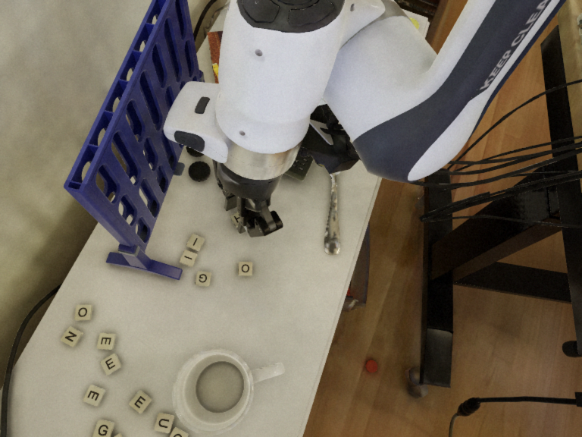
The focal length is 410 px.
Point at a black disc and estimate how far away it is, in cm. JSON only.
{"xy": [199, 168], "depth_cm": 60.7}
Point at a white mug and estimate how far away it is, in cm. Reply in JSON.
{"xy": [216, 391], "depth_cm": 50.2}
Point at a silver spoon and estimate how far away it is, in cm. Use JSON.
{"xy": [330, 249], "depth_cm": 58.2}
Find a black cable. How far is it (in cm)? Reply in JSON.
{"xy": [20, 329], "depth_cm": 50.6}
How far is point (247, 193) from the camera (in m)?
0.44
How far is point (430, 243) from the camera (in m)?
1.13
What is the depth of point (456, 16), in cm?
163.6
